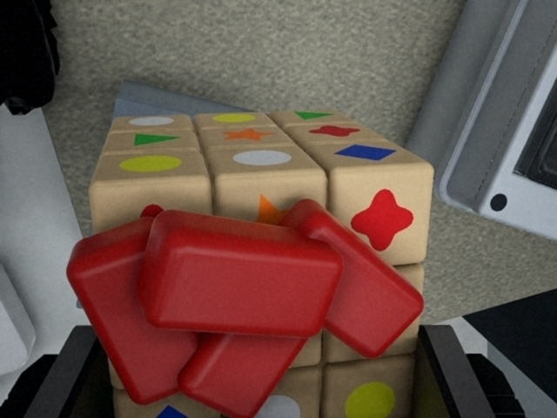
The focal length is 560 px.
At what distance from the camera does point (117, 329) appear in cm?

around 7.6 cm

Is point (360, 153) further away from the camera than point (553, 254)? Yes or no?

no

quick check: point (41, 367) or point (330, 248) closer to cam?

point (330, 248)

